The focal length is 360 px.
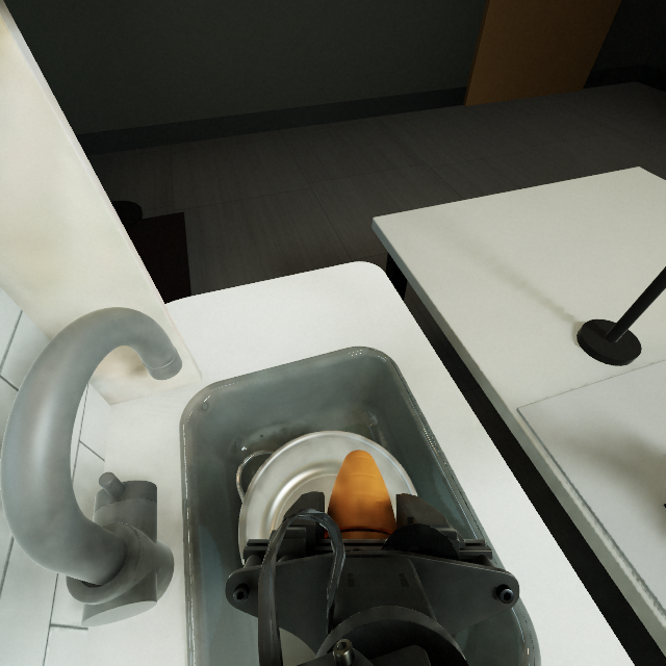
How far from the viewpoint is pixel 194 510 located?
0.232 meters

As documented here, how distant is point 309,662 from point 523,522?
20.8 centimetres

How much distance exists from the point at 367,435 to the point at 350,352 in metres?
0.082

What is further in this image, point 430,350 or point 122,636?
point 430,350

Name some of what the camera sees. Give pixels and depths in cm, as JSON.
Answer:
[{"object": "tap spout", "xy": [45, 494], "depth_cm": 13.0}, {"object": "tap lever", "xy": [110, 494], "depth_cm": 19.9}, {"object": "orange carrot", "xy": [350, 500], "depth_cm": 17.5}]

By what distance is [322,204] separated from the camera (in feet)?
5.040

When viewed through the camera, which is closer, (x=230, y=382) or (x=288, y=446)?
(x=288, y=446)

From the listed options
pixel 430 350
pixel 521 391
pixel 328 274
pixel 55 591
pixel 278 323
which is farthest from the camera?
pixel 521 391

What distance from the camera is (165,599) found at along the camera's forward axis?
0.205m

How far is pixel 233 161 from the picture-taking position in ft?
5.949

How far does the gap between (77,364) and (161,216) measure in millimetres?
1543

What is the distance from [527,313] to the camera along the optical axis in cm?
51.4

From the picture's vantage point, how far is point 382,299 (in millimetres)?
362

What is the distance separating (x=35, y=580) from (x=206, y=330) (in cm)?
20.7

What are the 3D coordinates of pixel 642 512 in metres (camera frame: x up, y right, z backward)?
(-0.168, 0.291, -0.337)

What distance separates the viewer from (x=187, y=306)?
0.359 metres

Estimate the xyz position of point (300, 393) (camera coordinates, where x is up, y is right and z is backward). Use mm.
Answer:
(-53, -29, -315)

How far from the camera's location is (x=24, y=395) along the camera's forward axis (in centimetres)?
13.2
